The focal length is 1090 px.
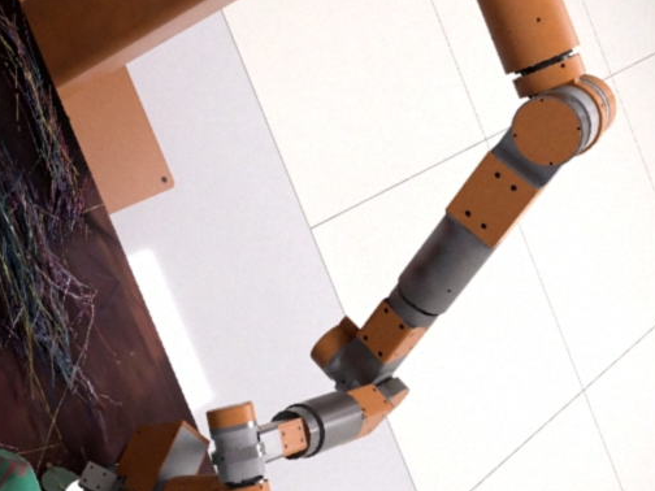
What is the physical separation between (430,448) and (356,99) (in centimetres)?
91.8

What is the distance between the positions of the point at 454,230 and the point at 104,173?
955 millimetres

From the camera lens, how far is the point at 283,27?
2.728 meters

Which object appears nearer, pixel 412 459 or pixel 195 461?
pixel 195 461

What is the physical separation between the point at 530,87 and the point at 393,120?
1.811 metres

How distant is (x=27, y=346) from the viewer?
123.1 cm

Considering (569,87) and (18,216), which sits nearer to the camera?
(569,87)

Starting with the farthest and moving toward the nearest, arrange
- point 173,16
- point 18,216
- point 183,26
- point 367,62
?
1. point 367,62
2. point 183,26
3. point 173,16
4. point 18,216

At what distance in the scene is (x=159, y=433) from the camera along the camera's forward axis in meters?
1.177

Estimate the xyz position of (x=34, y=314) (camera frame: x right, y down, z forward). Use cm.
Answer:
(-34.1, 8.1, 125.7)

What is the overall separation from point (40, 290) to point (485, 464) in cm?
190.4

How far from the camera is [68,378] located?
1283mm

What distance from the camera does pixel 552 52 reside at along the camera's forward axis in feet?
3.697

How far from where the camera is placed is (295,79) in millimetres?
2721

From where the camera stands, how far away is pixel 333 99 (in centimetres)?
280.2

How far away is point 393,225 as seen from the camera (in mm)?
2865

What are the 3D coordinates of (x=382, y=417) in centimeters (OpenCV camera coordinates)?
(6.3, 19.6, 125.7)

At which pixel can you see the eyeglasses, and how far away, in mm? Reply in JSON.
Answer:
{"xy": [64, 478], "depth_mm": 1254}
